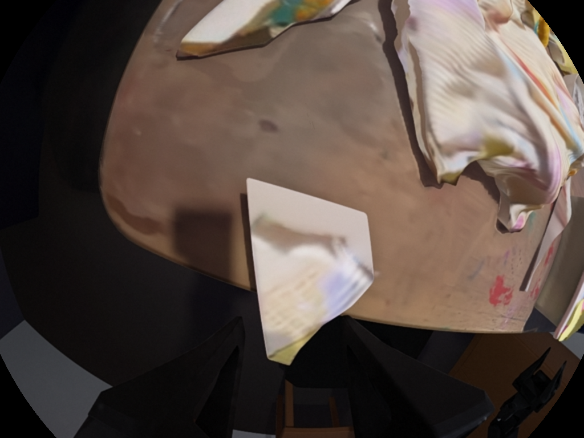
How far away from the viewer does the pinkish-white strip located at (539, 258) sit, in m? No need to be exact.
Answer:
The depth is 0.12 m.
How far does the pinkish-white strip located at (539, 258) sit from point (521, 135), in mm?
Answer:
169 mm
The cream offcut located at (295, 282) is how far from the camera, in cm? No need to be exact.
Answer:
9 cm, roughly.
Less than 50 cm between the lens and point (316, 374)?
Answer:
nope
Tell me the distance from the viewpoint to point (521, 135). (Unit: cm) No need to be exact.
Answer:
6 cm from the camera.
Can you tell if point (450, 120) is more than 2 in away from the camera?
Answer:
yep
